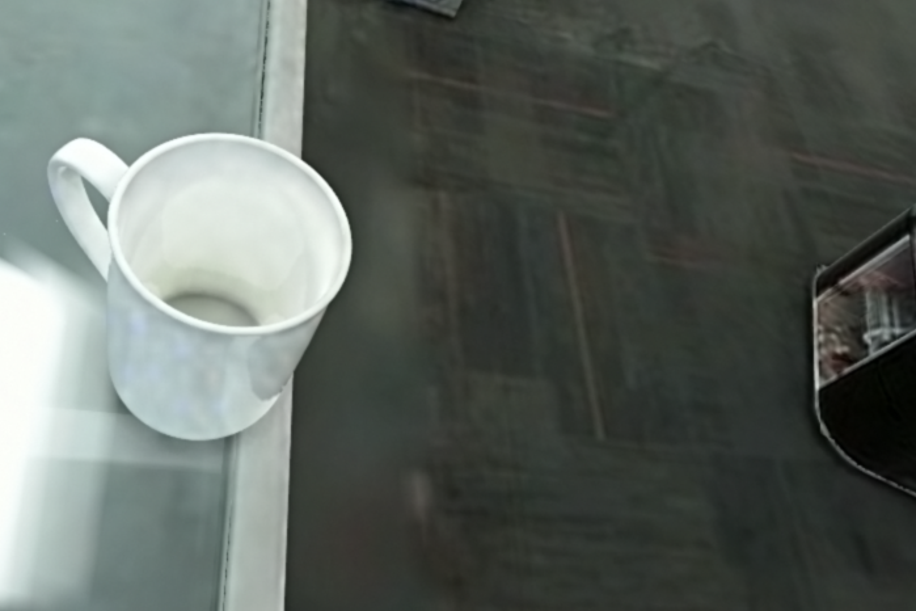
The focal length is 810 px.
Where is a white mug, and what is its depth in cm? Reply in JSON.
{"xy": [194, 281], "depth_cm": 39.7}
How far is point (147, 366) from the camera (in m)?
0.312
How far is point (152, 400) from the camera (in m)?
0.334
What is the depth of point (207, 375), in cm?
30.3
